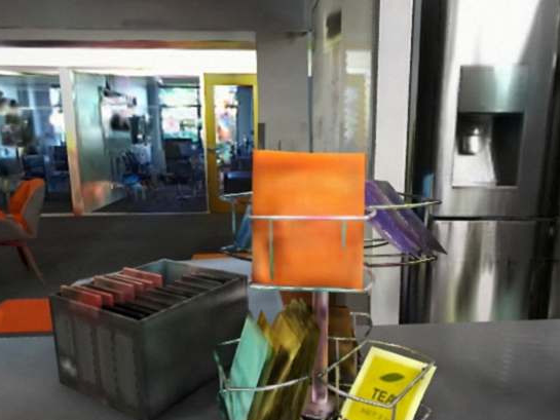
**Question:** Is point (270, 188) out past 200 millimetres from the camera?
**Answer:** Yep.

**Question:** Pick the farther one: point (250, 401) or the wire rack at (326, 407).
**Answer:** The wire rack at (326, 407).

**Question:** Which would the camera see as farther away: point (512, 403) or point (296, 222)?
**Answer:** Point (512, 403).

